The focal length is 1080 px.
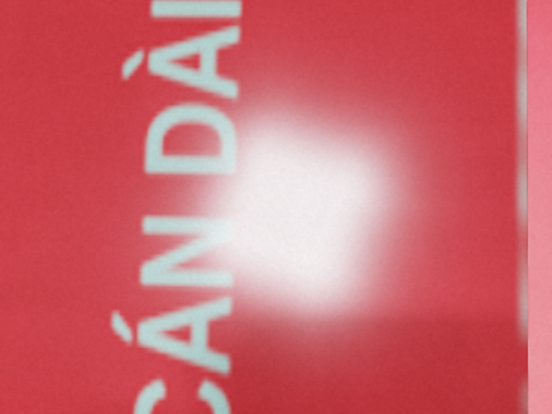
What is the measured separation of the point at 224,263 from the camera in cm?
12.7

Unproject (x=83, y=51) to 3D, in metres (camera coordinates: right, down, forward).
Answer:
(-0.023, -0.019, 0.131)

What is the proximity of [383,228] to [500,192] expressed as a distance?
0.014 m

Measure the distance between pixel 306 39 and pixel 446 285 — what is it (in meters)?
0.034

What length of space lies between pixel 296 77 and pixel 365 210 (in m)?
0.018

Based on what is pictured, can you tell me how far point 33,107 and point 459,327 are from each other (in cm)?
5.7

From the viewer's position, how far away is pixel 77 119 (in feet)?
0.427

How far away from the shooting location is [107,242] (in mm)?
128

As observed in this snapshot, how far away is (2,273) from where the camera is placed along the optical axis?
12.8 centimetres

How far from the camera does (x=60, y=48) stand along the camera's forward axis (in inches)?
5.18

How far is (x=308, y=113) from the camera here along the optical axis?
12.9 centimetres

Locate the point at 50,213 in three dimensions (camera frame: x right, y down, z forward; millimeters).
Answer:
(-27, 1, 128)

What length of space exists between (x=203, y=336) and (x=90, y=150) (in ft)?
0.086

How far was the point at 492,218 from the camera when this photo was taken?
0.416ft

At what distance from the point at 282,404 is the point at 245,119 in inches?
1.34

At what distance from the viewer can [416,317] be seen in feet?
0.411

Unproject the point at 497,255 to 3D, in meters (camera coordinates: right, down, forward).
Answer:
(0.026, 0.006, 0.126)

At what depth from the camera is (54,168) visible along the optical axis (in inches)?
5.09
